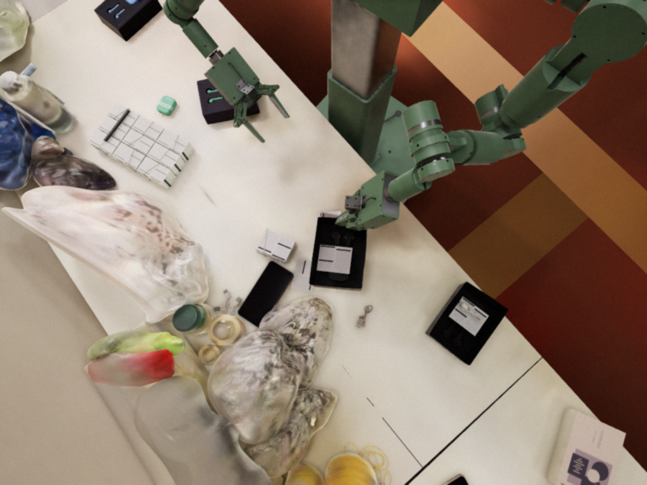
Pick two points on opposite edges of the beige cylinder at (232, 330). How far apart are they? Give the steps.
Real size ≈ 9.8 cm
Edges: (207, 330), (246, 330)
Apparent size = 246 - 207 = 39 px
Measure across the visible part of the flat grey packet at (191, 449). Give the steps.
Real size ≈ 15.9 cm
Edges: (166, 468), (230, 421)
Apparent size = √((230 - 166)² + (468 - 421)²) = 79 px
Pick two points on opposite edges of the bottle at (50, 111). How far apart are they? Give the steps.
Real size ≈ 17.2 cm
Edges: (25, 86), (69, 130)
Apparent size = √((69 - 25)² + (130 - 86)²) = 62 px
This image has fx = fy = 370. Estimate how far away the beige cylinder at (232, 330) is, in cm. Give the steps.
Depth = focal length · real size / apparent size = 370 · 9.8 / 39 = 93.0 cm
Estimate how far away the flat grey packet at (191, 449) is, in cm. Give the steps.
Depth = focal length · real size / apparent size = 370 · 15.9 / 79 = 74.5 cm
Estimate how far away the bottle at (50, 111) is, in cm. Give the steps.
Depth = focal length · real size / apparent size = 370 · 17.2 / 62 = 102.6 cm
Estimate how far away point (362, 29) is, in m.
0.777
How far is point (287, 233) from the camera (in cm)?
103.9
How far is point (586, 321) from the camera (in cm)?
168.1
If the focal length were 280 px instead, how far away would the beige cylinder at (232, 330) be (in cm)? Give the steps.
Depth = focal length · real size / apparent size = 280 · 9.8 / 39 = 70.4 cm
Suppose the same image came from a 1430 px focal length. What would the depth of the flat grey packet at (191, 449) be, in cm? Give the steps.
Depth = focal length · real size / apparent size = 1430 · 15.9 / 79 = 287.8 cm
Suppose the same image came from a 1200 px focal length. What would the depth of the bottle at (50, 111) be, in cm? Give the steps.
Depth = focal length · real size / apparent size = 1200 · 17.2 / 62 = 332.9 cm
